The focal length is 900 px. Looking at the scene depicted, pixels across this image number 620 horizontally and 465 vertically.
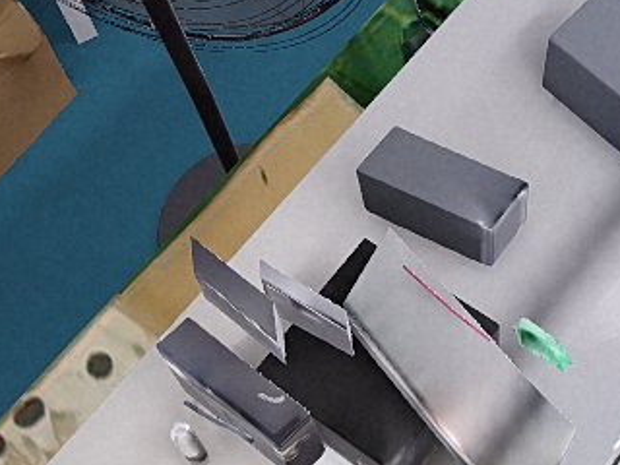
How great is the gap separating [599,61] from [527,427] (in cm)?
35.9

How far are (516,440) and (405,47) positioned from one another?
985mm

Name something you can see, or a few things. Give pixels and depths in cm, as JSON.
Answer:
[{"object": "flat box", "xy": [400, 322], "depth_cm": 70.9}]

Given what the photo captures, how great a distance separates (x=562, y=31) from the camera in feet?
2.773

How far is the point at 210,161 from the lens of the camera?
2.294 meters

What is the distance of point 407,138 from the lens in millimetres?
819

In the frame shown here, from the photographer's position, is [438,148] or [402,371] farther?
[438,148]

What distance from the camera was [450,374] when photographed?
68.4 cm

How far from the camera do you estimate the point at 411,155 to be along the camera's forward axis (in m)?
0.808

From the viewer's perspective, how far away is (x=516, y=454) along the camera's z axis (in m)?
0.650

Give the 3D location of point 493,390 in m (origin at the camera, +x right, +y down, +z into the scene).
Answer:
(0.141, 0.120, 0.674)

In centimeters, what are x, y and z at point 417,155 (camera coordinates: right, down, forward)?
(9.7, -6.7, 80.8)

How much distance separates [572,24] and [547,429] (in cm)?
39.6

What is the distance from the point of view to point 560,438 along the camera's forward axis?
2.133 ft

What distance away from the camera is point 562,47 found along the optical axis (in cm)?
83.9

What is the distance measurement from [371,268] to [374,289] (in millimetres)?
19
